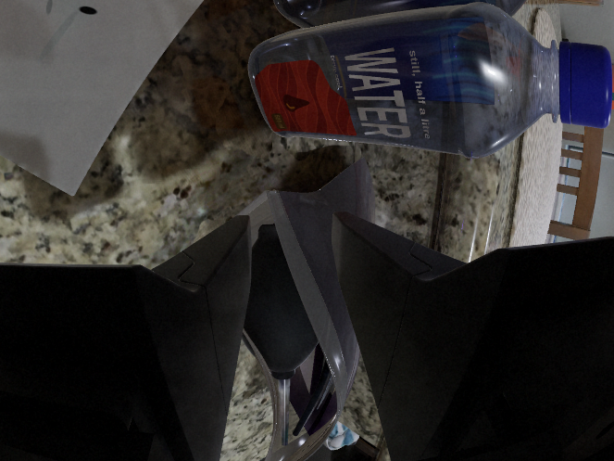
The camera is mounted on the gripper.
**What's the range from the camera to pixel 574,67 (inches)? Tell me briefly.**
3.6 inches.

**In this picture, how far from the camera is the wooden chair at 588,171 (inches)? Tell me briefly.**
It's about 28.6 inches away.

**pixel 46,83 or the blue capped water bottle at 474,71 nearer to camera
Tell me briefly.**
Closer: pixel 46,83

